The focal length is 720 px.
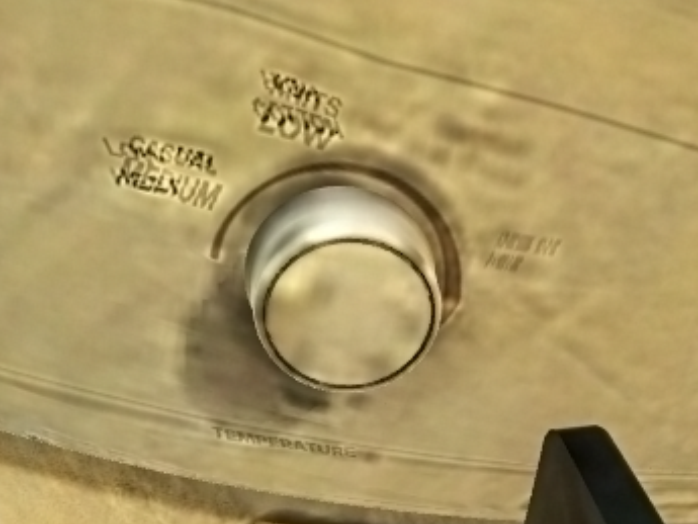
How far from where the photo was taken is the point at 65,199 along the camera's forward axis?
0.444 feet

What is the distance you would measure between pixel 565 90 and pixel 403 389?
73 mm

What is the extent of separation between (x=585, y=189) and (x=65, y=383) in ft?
0.397

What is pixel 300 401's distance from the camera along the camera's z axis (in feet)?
0.525

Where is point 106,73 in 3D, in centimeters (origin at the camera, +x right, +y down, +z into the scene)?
(-4.5, -3.5, 12.6)

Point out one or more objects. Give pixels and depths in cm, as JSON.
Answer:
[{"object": "dryer control knob", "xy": [375, 284], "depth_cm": 12.8}]

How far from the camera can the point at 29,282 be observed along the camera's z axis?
0.143 m

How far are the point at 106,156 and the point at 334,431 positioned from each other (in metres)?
0.080

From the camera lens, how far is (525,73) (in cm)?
13.3

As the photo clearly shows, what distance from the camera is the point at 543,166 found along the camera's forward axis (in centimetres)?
14.1

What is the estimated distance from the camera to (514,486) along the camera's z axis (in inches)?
7.00

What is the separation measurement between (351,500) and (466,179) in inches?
3.40

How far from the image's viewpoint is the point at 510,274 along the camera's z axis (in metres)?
0.151

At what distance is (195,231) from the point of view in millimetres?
141

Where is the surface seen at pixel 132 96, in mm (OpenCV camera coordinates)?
(-41, -31, 128)
